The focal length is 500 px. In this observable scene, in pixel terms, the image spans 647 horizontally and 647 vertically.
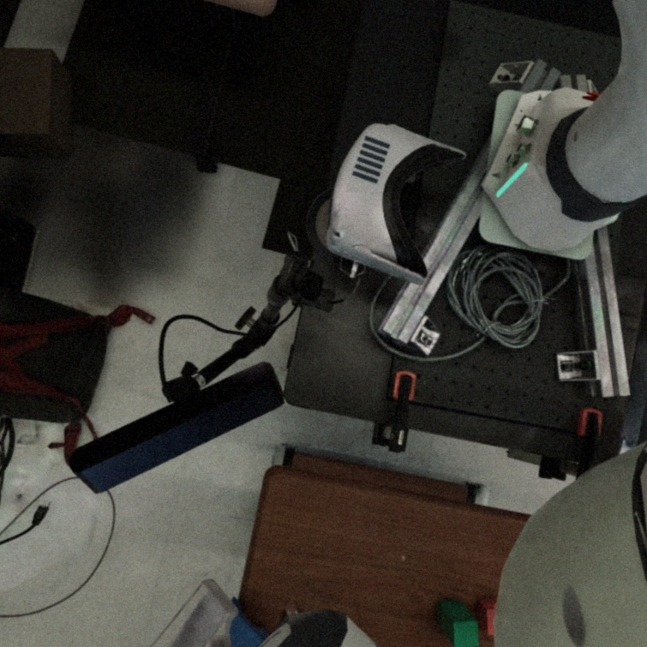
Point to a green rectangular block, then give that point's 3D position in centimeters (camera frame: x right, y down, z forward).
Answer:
[463,622], at (16.0, 34.2, 57.0)

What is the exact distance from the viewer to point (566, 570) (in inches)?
4.74

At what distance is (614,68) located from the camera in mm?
765

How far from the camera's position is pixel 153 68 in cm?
146.7

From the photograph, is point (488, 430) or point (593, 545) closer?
point (593, 545)

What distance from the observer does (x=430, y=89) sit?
74.9cm

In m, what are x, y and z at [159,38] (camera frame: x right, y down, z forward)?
(-0.489, -0.851, 1.480)

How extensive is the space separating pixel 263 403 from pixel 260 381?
0.067 feet

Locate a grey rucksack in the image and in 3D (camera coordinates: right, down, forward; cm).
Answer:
[51,360], at (-64.9, 8.8, 118.3)

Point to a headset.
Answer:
[351,227]

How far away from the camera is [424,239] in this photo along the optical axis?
70.8cm

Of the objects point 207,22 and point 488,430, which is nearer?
point 488,430

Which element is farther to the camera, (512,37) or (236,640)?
(512,37)

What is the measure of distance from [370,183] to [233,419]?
1.016ft

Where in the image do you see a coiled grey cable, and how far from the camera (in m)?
[516, 277], 0.691 m

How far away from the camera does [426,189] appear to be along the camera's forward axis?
28.22 inches

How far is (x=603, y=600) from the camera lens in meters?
0.107

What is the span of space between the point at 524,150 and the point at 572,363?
0.975 feet

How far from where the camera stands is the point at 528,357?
0.700m

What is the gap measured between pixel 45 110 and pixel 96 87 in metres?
0.212

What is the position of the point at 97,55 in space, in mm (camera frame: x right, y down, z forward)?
(-666, -790, 1458)
